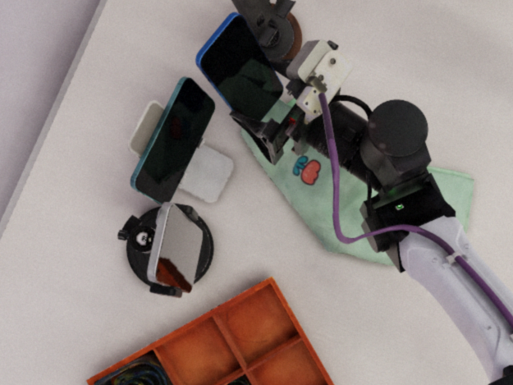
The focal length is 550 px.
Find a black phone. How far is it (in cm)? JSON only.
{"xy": [182, 108], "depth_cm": 64.5}
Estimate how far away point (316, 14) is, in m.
0.76
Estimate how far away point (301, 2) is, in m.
0.76
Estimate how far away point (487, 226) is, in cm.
77.6
